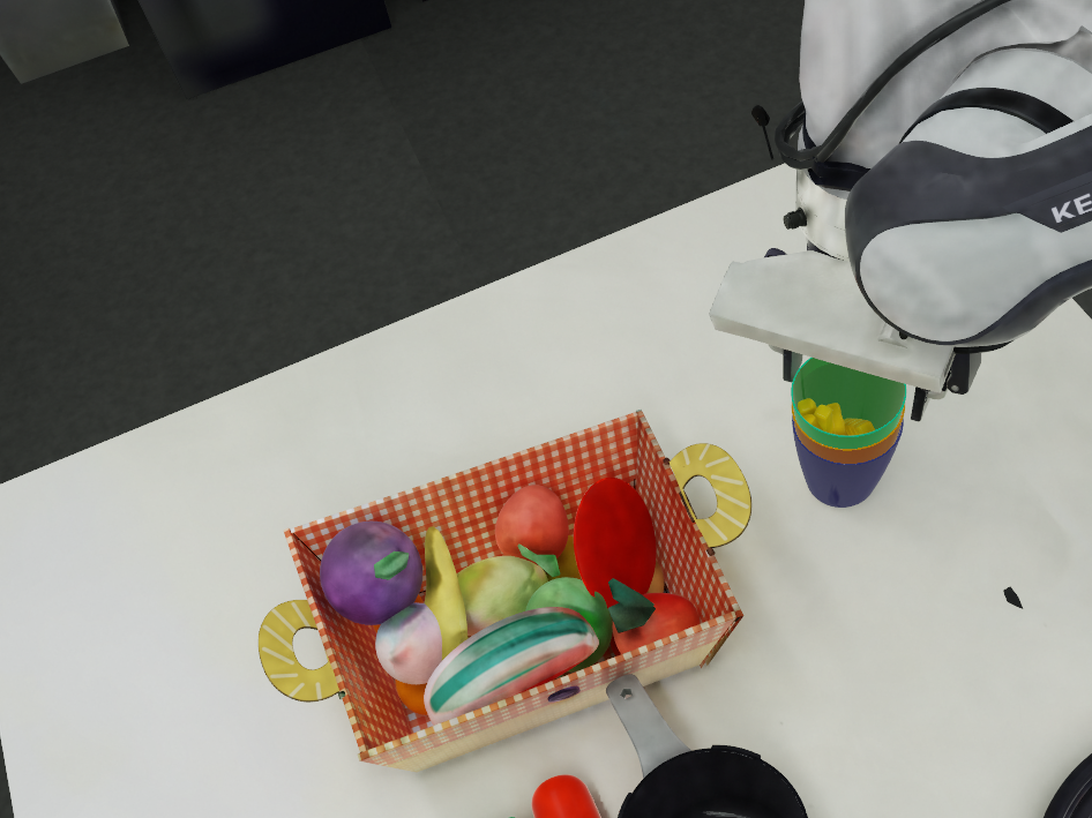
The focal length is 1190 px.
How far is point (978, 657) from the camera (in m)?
0.83
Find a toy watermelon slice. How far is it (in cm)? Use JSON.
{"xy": [484, 662], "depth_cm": 74.7}
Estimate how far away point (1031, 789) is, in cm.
77.6
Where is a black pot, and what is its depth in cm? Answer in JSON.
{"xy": [716, 811], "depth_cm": 78.6}
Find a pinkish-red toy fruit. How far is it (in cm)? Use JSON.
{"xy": [544, 523], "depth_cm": 82.7}
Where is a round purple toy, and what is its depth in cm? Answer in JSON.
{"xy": [361, 584], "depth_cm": 78.6}
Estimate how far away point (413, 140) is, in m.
2.34
